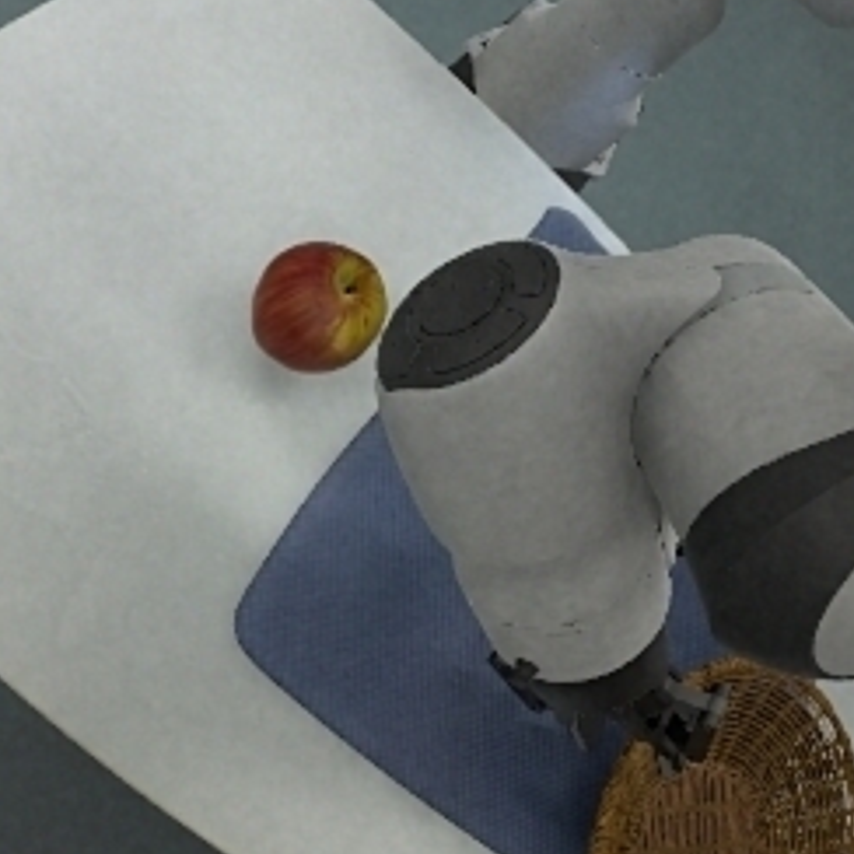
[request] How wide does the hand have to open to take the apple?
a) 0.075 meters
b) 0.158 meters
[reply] a) 0.075 meters
